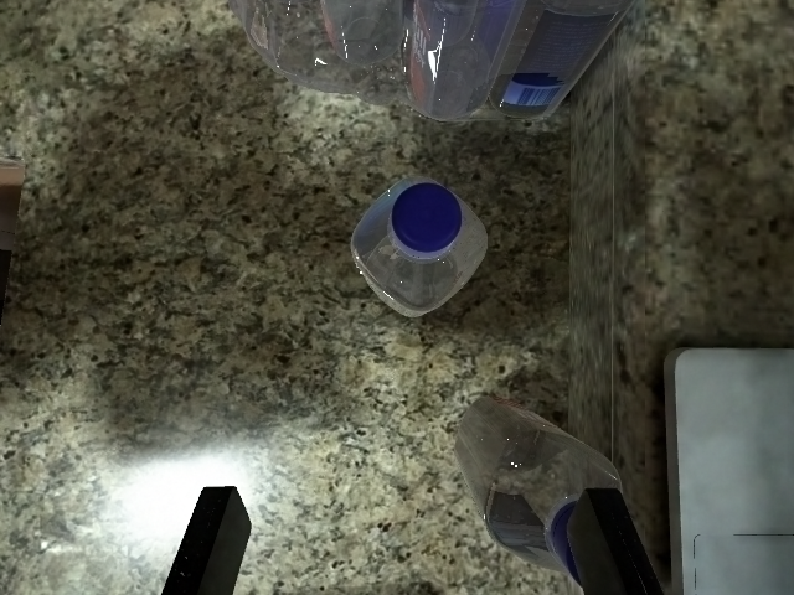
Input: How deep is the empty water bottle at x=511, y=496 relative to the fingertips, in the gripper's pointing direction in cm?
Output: 3.8cm
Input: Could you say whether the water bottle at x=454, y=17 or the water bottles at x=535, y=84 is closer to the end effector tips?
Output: the water bottle
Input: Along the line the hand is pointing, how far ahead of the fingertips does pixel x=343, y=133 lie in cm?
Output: 30.2cm
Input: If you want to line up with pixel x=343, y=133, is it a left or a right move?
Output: left
